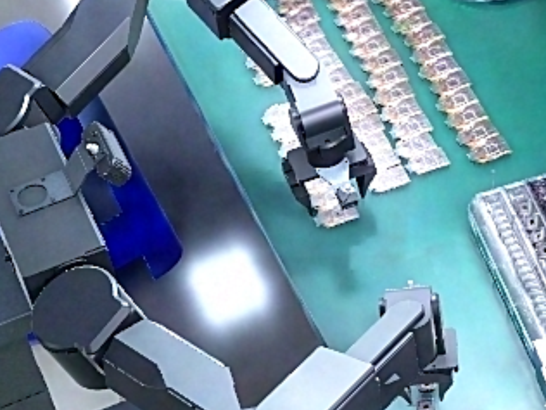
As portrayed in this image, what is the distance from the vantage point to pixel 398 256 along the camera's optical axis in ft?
10.072

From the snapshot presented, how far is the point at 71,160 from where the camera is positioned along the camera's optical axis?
9.333ft

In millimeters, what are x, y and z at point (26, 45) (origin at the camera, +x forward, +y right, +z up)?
(3967, -444, 287)

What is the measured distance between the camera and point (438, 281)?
3.027 meters

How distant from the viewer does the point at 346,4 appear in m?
3.449

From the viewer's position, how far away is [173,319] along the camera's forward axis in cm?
406.4

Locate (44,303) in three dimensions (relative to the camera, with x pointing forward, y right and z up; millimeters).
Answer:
(2724, -283, -122)

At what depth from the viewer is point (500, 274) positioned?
296.8 centimetres

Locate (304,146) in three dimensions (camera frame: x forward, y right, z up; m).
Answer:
(2.995, 0.044, 0.081)

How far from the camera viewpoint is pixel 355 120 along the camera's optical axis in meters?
3.259

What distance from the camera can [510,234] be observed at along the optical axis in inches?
119.20

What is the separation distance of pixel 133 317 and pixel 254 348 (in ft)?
4.330

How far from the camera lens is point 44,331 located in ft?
8.849
